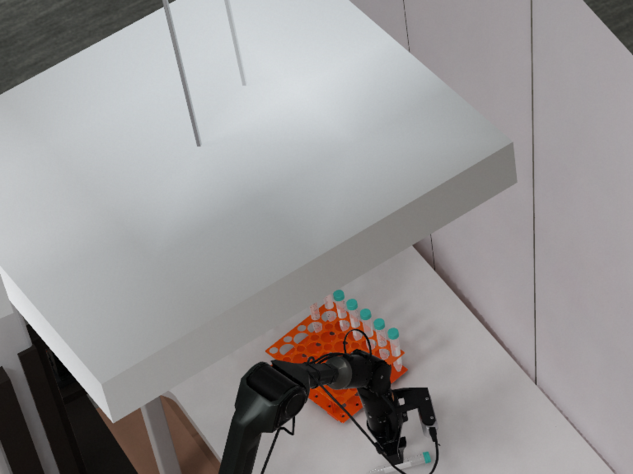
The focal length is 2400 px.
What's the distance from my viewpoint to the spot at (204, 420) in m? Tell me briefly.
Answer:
About 4.48 meters.
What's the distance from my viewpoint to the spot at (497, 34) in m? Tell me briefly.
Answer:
About 3.97 meters.
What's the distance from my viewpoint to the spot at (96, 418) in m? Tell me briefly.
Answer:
About 4.47 meters.
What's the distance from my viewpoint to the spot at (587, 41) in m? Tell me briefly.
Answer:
About 3.66 meters.
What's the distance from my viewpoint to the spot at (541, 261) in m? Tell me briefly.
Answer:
About 4.20 meters.
